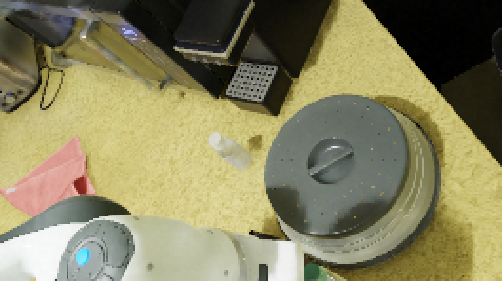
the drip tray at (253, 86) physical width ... 0.102 metres
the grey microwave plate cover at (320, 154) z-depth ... 0.735 metres
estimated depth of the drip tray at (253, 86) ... 0.875 metres
